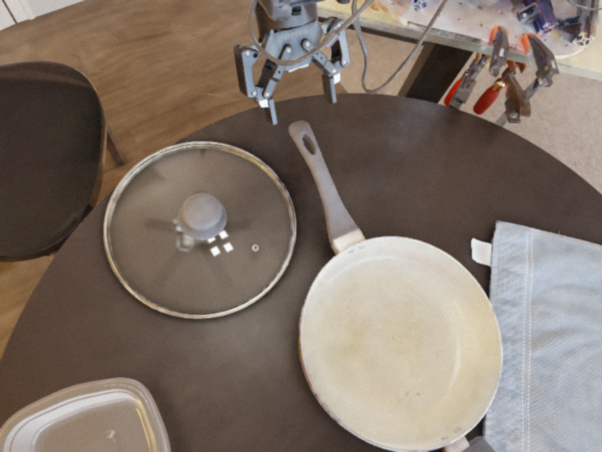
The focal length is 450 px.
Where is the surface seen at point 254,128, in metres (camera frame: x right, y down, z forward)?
(-0.075, -0.158, 0.720)

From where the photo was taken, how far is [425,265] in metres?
0.656

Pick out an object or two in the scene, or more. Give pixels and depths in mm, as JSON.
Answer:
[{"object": "pan", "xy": [416, 376], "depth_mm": 614}, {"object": "glass lid", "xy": [220, 208], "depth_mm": 602}]

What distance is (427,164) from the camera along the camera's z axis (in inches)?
29.34

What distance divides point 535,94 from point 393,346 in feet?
5.356

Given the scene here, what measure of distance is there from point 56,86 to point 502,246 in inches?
38.76

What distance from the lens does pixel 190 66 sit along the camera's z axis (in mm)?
1638

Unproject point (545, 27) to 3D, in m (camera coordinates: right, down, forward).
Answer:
(0.427, -0.348, 0.779)

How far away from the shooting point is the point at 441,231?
70.5 cm

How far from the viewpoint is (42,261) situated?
4.316ft

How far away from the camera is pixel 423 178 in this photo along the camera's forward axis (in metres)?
0.734

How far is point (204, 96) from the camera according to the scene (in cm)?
160.0

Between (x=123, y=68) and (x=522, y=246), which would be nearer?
(x=522, y=246)

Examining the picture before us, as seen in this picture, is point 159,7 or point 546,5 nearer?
point 546,5

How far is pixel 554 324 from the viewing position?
668 millimetres

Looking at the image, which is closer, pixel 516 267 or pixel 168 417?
pixel 168 417

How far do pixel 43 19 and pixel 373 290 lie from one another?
1656 mm

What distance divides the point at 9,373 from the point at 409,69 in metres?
1.677
